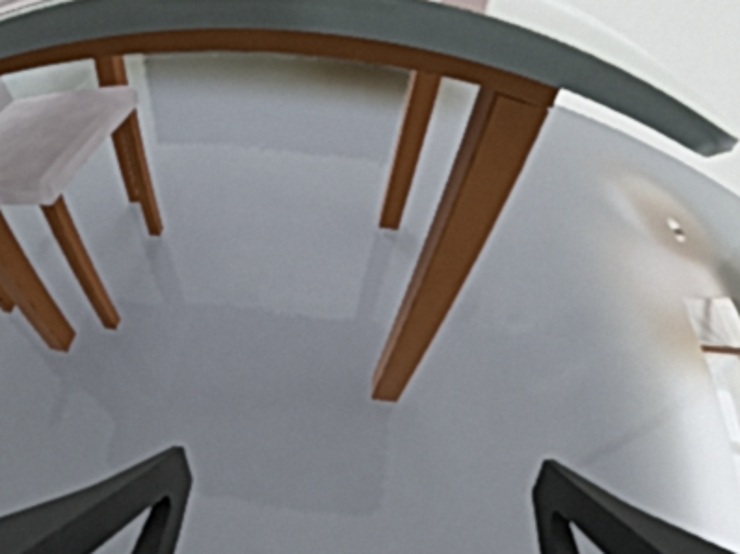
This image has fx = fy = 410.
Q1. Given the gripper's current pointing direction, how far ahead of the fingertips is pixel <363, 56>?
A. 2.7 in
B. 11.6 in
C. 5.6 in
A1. B

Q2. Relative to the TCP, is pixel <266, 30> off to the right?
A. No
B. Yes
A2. A

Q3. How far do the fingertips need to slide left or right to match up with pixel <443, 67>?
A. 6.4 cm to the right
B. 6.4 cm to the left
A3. A

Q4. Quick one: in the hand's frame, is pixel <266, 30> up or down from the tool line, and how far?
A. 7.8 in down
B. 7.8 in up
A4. B

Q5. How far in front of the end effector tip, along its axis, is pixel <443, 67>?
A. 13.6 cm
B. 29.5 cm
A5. B

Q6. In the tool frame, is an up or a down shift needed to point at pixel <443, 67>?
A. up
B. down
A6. A

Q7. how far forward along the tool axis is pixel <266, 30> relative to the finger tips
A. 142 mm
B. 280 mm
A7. B

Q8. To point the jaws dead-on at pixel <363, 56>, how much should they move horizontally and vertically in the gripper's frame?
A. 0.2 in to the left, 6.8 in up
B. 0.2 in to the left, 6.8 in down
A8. A

